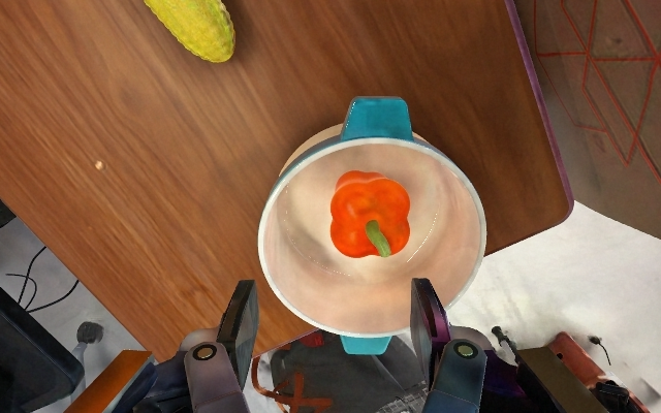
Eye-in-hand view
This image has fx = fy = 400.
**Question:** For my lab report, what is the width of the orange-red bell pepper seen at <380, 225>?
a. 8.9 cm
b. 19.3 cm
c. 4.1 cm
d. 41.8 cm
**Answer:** c.

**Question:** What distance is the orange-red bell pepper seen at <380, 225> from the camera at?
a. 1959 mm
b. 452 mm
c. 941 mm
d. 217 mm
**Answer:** d.

